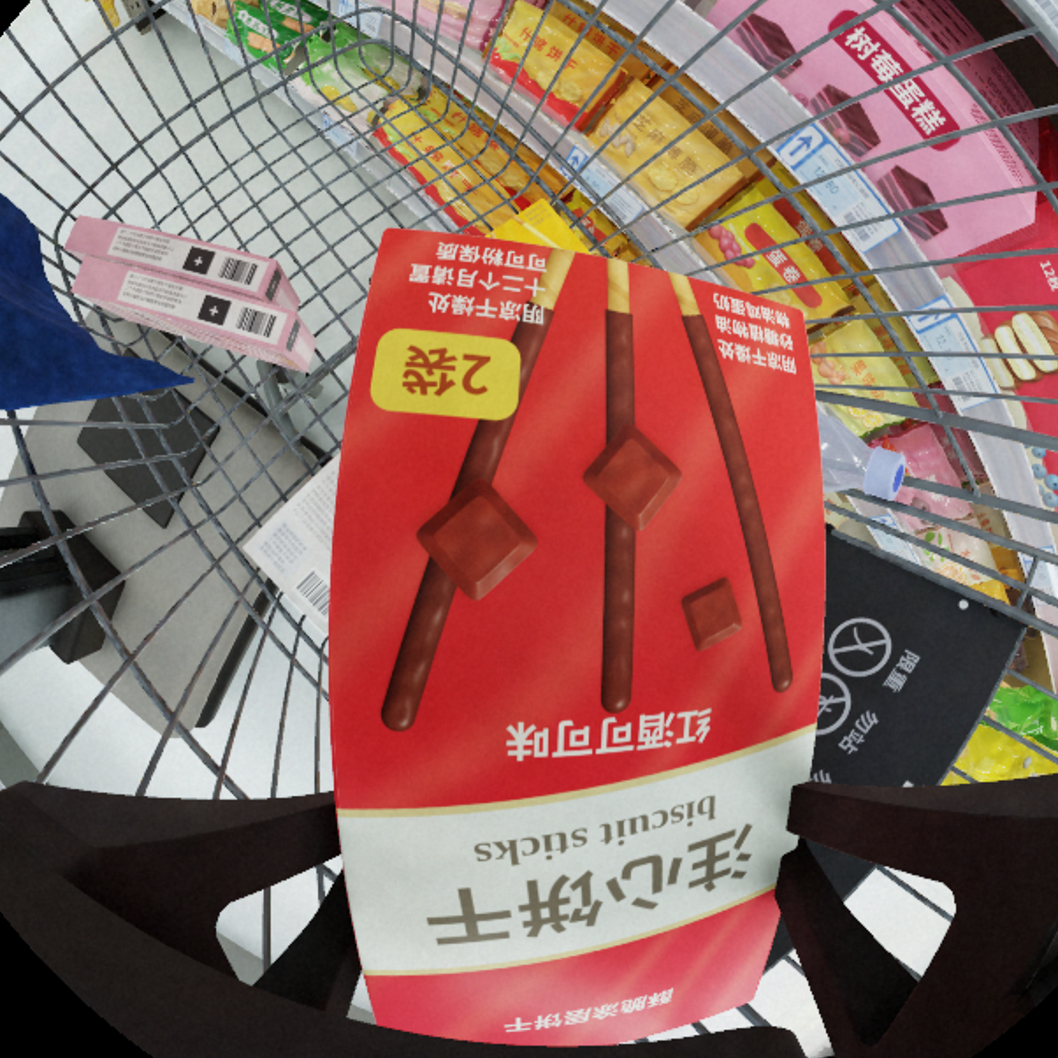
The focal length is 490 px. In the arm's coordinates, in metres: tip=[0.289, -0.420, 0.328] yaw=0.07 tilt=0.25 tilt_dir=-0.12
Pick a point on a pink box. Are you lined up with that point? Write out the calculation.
Pink box: pixel (155, 310)
Where the gripper would land: (479, 595)
Gap right in the picture ~ -0.193 m
Gap up in the picture ~ 0.164 m
Picture right, in the arm's axes = (cos(yaw), sin(yaw)) = (cos(0.07), sin(0.07)) = (0.998, 0.070)
Picture up, in the arm's axes = (-sin(yaw), cos(yaw)) = (-0.070, 0.998)
Move = gap right * picture right + gap up * picture up = -0.193 * (0.998, 0.070) + 0.164 * (-0.070, 0.998) = (-0.204, 0.150) m
New position = tip + move = (0.289, -0.420) + (-0.204, 0.150) = (0.085, -0.270) m
Distance to move = sqrt((-0.204)**2 + 0.150**2) = 0.253 m
Lined up (within 0.02 m)? 0.253 >= 0.02, so no
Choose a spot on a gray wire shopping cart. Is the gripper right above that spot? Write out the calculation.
Gray wire shopping cart: pixel (942, 631)
Where the gripper would land: (479, 595)
Gap right in the picture ~ 0.219 m
Gap up in the picture ~ -0.007 m
Picture right, in the arm's axes = (cos(yaw), sin(yaw)) = (cos(0.07), sin(0.07)) = (0.998, 0.070)
Picture up, in the arm's axes = (-sin(yaw), cos(yaw)) = (-0.070, 0.998)
Move = gap right * picture right + gap up * picture up = 0.219 * (0.998, 0.070) + (-0.007) * (-0.070, 0.998) = (0.219, 0.008) m
New position = tip + move = (0.289, -0.420) + (0.219, 0.008) = (0.508, -0.412) m
Distance to move = sqrt(0.219**2 + 0.008**2) = 0.219 m
Lined up (within 0.02 m)? 0.219 >= 0.02, so no
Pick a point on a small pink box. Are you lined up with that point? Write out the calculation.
Small pink box: pixel (146, 243)
Where the gripper would land: (479, 595)
Gap right in the picture ~ -0.208 m
Gap up in the picture ~ 0.204 m
Picture right, in the arm's axes = (cos(yaw), sin(yaw)) = (cos(0.07), sin(0.07)) = (0.998, 0.070)
Picture up, in the arm's axes = (-sin(yaw), cos(yaw)) = (-0.070, 0.998)
Move = gap right * picture right + gap up * picture up = -0.208 * (0.998, 0.070) + 0.204 * (-0.070, 0.998) = (-0.222, 0.189) m
New position = tip + move = (0.289, -0.420) + (-0.222, 0.189) = (0.067, -0.231) m
Distance to move = sqrt((-0.222)**2 + 0.189**2) = 0.292 m
Lined up (within 0.02 m)? 0.292 >= 0.02, so no
